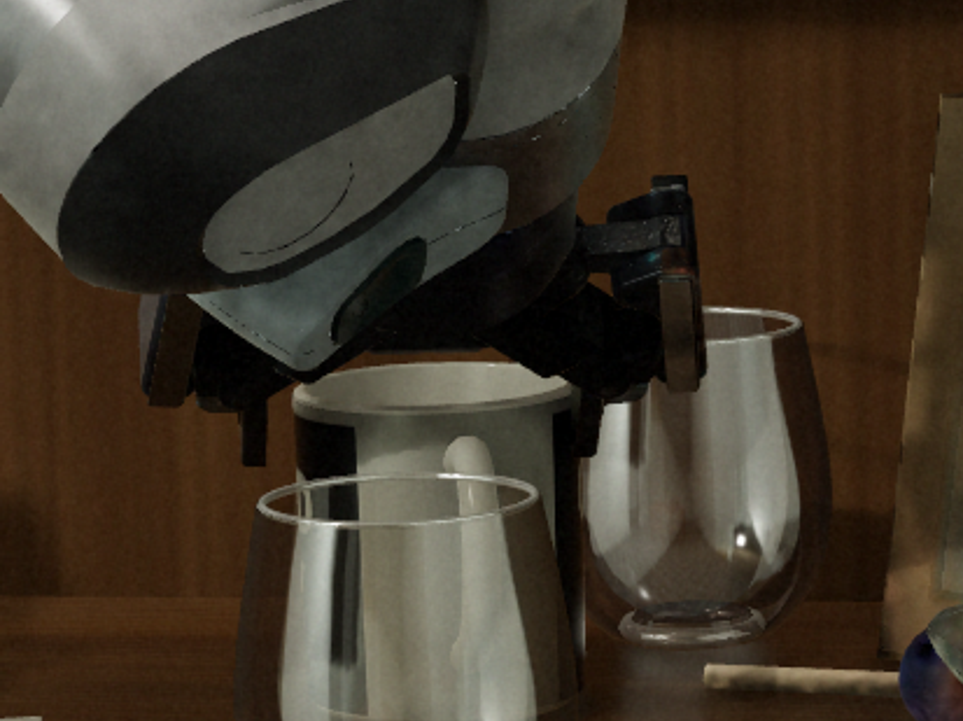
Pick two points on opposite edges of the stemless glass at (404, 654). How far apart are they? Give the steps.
Real size ≈ 8.2 cm
Edges: (236, 654), (573, 654)
Size in pixels = 573 - 236 = 337 px
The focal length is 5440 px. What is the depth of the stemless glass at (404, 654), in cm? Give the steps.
Depth = focal length * real size / size in pixels = 5440 * 8.2 / 337 = 132.4 cm
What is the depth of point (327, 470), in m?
1.50
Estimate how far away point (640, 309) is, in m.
1.43
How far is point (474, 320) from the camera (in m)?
1.39
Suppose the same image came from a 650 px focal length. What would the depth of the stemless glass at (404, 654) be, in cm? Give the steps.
Depth = focal length * real size / size in pixels = 650 * 8.2 / 337 = 15.8 cm
